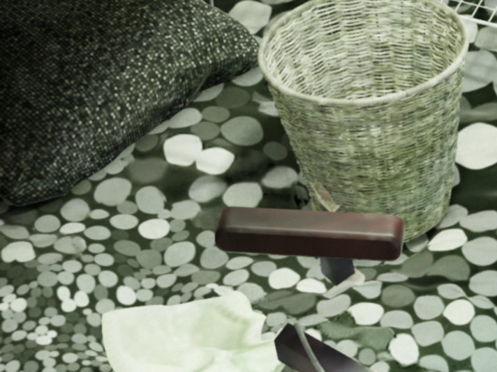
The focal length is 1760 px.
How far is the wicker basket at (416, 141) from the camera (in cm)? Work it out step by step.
Physical size ≈ 24.7 cm
Edge pixels: (273, 101), (458, 122)
Size in the image = √((458 - 273)² + (122 - 101)²) = 186 px
Depth = focal length · physical size / size in the image = 1760 · 24.7 / 186 = 233.7 cm
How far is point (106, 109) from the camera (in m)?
2.521
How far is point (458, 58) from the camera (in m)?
2.271
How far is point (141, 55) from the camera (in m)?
2.567
